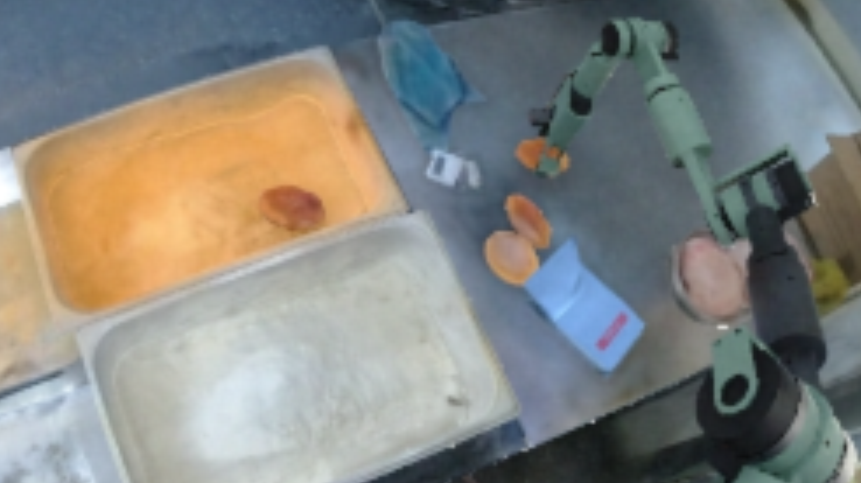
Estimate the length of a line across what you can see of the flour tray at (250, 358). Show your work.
Physical span ≈ 53.0 cm
Edge pixels: (112, 448), (475, 312)
Apparent span = sqrt((475 - 112)^2 + (448 - 312)^2) = 388 px
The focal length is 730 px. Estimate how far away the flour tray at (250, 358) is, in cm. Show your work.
Distance from the camera = focal length * physical span / apparent span = 730 * 53.0 / 388 = 99.7 cm
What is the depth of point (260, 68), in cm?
108.4
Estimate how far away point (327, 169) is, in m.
1.17
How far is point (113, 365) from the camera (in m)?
0.99
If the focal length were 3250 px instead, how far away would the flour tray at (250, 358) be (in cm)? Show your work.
Distance from the camera = focal length * physical span / apparent span = 3250 * 53.0 / 388 = 443.9 cm
